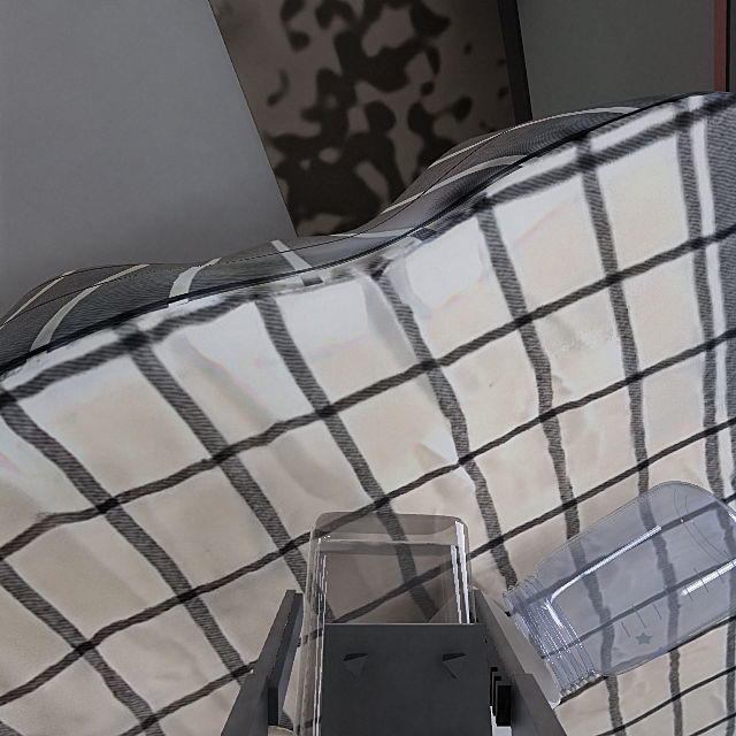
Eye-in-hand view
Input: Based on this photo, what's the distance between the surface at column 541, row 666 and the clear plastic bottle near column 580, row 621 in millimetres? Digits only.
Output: 48
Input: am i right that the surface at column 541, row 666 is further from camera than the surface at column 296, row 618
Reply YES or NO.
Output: YES.
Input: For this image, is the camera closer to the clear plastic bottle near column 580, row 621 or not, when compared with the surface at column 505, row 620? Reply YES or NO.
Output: YES.
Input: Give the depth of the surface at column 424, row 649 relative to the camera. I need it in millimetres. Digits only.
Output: 82
